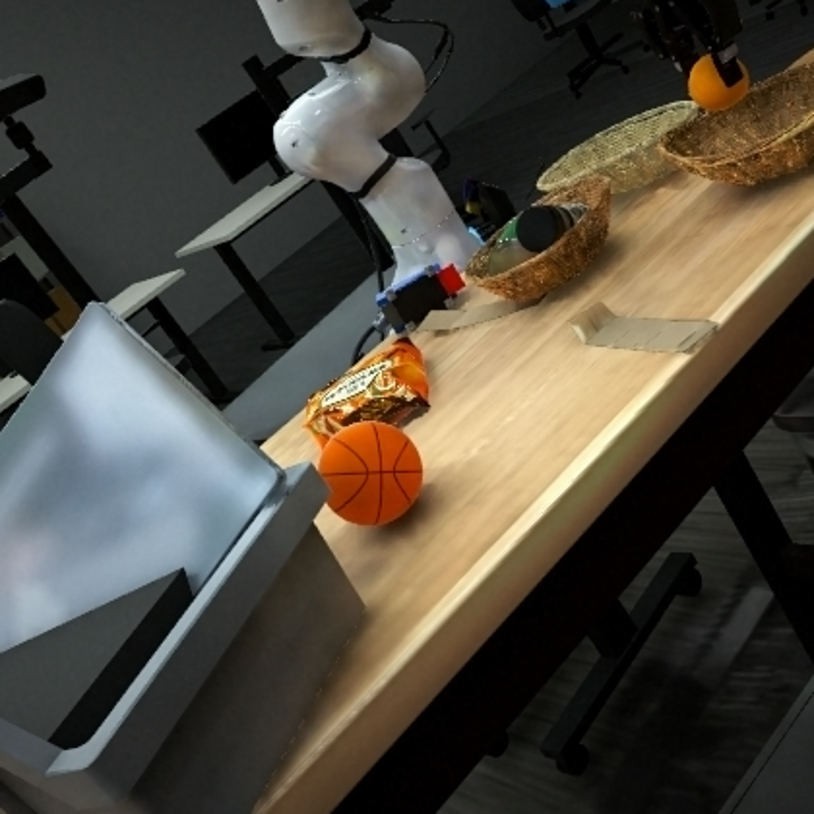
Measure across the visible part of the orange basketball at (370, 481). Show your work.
Physical size ≈ 8.5 cm
Endpoints: (370, 420), (370, 524)
Size in the image = 524 − 420 = 104 px
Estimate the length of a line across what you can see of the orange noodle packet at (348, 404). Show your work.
Physical size ≈ 14.0 cm
Endpoints: (302, 426), (424, 369)
Size in the image = √((424 − 302)² + (426 − 369)²) = 135 px
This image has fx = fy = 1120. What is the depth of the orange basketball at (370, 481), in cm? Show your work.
Distance = focal length × physical size / size in the image = 1120 × 8.5 / 104 = 91.5 cm
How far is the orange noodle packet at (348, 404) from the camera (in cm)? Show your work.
Distance = focal length × physical size / size in the image = 1120 × 14.0 / 135 = 116.1 cm
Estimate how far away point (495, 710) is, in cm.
80.1
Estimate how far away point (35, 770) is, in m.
0.59
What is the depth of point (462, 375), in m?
1.15
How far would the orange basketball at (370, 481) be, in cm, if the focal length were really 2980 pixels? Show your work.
Distance = focal length × physical size / size in the image = 2980 × 8.5 / 104 = 243.6 cm
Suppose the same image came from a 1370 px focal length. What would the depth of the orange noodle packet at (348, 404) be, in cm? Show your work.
Distance = focal length × physical size / size in the image = 1370 × 14.0 / 135 = 142.1 cm
